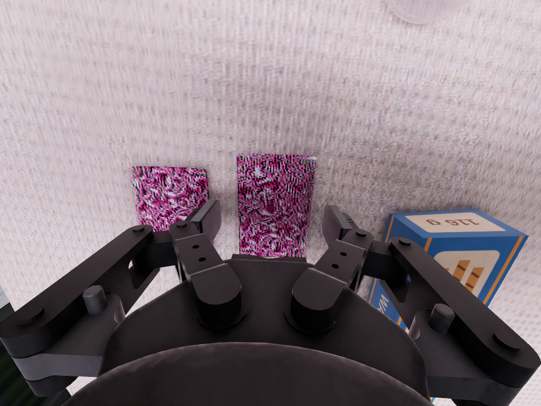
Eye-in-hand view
1. in gripper-cam coordinates, is the pink card at [272, 191] an up move or a down move?
A: up
B: down
A
2. in gripper-cam coordinates, is the point at [528, 169] an up move or a down move?
A: up
B: down
A
3. in gripper-cam coordinates, is the point at [352, 134] an up move or a down move?
A: up
B: down
A
4. How much do the fingers need to go left or right to get in line with the point at [352, 134]?
A: 5.5 cm to the left
B: 5.5 cm to the right
B
5. The distance from the gripper fingertips to the point at [308, 209] is what?
A: 1.6 cm
B: 3.1 cm
C: 6.2 cm
D: 12.4 cm
B
6. How far forward, along the gripper's axis, is the pink card at [272, 191] from the tips of the jaws?
1.3 cm
7. Which way should the end effector shift to line up with the point at [528, 169], left or right?
A: right
B: left
A
